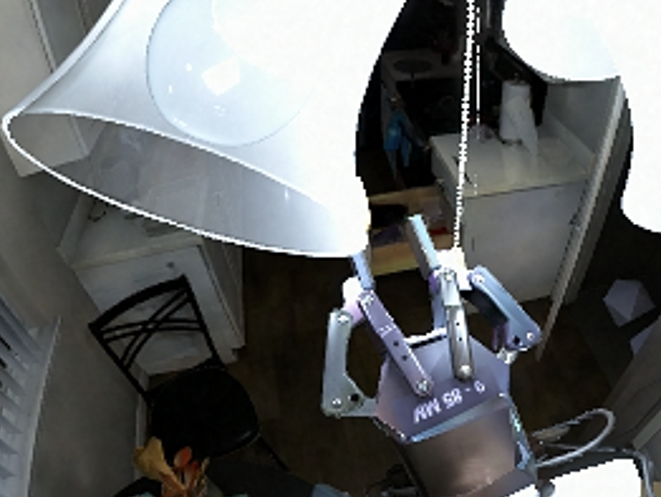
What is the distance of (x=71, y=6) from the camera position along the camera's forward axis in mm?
1423

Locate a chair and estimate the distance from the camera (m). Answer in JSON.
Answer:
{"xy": [213, 420], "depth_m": 1.724}

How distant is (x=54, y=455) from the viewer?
139.4 centimetres

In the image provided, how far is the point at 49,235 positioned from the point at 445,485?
196.9cm

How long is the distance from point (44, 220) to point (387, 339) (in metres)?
1.902

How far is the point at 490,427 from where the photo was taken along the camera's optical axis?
0.215m

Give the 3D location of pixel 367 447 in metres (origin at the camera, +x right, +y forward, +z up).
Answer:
(0.148, 2.024, -0.918)

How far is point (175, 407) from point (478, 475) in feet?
5.945

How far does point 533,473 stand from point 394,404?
8.5 cm

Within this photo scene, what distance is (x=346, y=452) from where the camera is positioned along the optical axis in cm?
201.9

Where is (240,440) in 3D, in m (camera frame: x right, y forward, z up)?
(-0.357, 1.656, -0.715)

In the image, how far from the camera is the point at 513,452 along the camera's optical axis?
21.2 cm

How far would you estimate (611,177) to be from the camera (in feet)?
6.009

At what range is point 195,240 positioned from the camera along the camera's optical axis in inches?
73.81

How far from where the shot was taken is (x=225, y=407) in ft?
5.776
